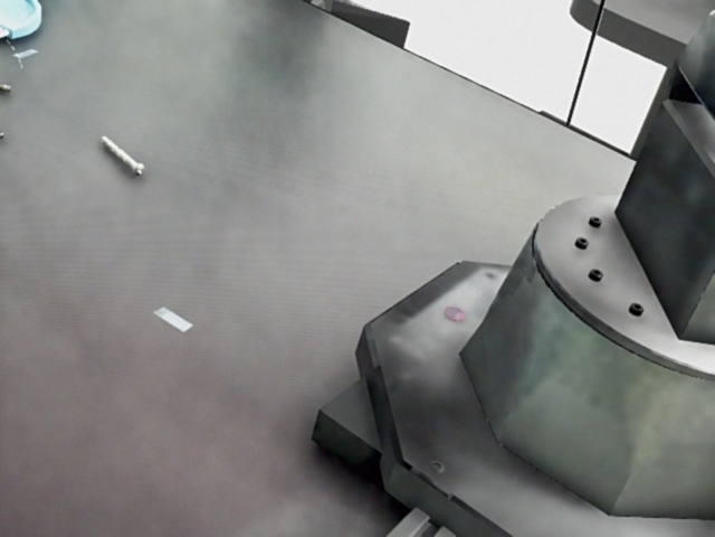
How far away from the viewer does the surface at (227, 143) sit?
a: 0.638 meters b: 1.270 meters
a
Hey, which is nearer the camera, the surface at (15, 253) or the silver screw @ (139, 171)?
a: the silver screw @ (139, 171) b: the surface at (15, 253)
b
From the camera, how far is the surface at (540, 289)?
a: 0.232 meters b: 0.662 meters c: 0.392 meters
c
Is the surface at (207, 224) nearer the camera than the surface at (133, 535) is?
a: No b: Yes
a
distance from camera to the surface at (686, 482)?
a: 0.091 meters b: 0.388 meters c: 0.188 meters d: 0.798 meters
b
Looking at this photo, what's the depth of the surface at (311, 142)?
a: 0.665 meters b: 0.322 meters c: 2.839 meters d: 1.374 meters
a
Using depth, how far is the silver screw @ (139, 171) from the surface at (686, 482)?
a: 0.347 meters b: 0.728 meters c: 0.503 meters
a
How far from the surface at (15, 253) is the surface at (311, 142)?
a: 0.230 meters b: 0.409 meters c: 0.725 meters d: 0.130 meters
a
